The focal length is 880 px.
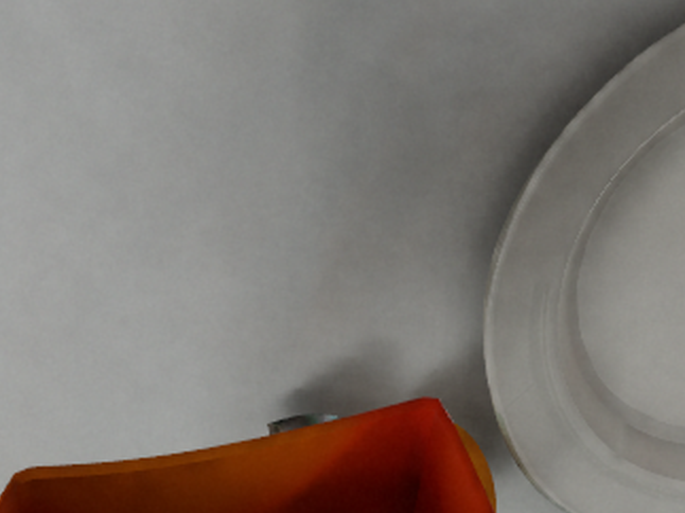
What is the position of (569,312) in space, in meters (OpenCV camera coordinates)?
(0.057, 0.014, 0.237)

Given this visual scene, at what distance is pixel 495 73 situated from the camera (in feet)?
0.68

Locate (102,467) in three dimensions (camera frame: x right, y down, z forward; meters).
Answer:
(-0.033, 0.029, 0.119)

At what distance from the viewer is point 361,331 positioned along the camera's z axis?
23.1 centimetres

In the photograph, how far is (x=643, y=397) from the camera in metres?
0.26

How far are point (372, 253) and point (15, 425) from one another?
0.331 feet

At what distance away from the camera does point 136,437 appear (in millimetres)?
230

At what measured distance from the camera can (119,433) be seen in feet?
0.75

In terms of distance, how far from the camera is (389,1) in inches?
7.65

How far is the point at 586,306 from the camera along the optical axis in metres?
0.24

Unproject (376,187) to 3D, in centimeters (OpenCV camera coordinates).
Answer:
(0.8, -1.7, 21.4)

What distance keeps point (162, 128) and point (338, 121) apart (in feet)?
0.13

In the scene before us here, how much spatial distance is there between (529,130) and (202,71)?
0.08m

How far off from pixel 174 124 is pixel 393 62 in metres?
0.05

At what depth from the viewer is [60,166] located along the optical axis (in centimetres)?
19.3

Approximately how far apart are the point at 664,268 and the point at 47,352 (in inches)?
6.21

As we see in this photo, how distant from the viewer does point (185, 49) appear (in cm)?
18.8

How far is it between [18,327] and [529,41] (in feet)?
0.46
